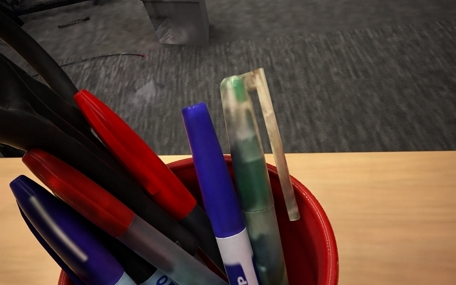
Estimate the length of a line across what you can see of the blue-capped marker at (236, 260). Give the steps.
Actual span ~ 1.1 cm
Edge pixels: (224, 264), (253, 256)
Apparent span = sqrt((253 - 224)**2 + (264 - 256)**2) = 30 px
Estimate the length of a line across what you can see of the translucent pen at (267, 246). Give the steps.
Actual span ~ 1.0 cm
Edge pixels: (252, 249), (281, 244)
Apparent span = sqrt((281 - 252)**2 + (249 - 244)**2) = 29 px
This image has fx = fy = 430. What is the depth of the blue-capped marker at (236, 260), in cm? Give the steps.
Distance = focal length * actual span / apparent span = 430 * 1.1 / 30 = 15.8 cm
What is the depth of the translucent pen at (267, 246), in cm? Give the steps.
Distance = focal length * actual span / apparent span = 430 * 1.0 / 29 = 14.8 cm
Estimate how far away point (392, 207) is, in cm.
23.3
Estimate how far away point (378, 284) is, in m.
0.204
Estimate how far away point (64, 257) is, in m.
0.134
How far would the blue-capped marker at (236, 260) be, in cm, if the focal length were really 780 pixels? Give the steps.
Distance = focal length * actual span / apparent span = 780 * 1.1 / 30 = 28.6 cm
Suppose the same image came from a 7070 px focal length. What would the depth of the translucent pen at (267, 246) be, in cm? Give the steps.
Distance = focal length * actual span / apparent span = 7070 * 1.0 / 29 = 243.8 cm
